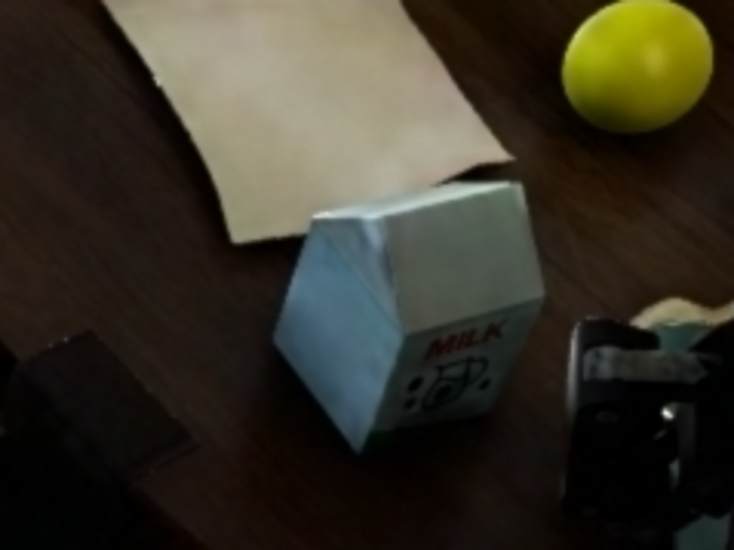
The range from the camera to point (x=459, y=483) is 29.6 inches.
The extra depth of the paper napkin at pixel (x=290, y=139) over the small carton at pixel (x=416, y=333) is 4.5 inches.
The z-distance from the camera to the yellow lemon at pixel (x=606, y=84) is 33.9 inches.
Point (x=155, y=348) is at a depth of 29.8 inches.
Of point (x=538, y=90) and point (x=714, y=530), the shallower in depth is point (x=714, y=530).
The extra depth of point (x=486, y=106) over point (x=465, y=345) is 5.9 inches.
